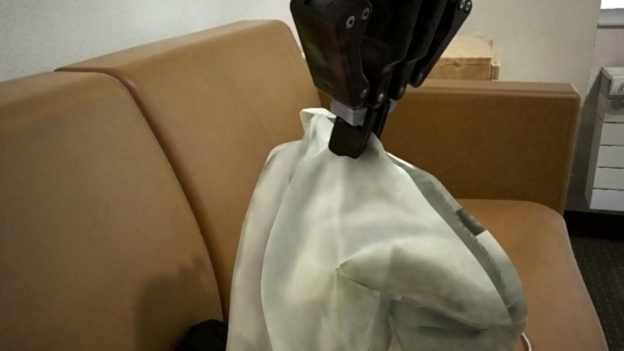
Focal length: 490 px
The camera sees the spot at pixel x=563, y=11 at a depth of 157.1 centimetres.
Of the two, the spot at pixel x=426, y=10 and the spot at pixel x=254, y=304, the farther is the spot at pixel x=254, y=304.
The depth of the spot at pixel x=343, y=161 is 28.5 centimetres.
The difference in camera distance, the spot at pixel x=136, y=168 minus the spot at pixel x=397, y=47, is 34.7 centimetres.
The depth of the spot at pixel x=426, y=243 is 24.2 centimetres.
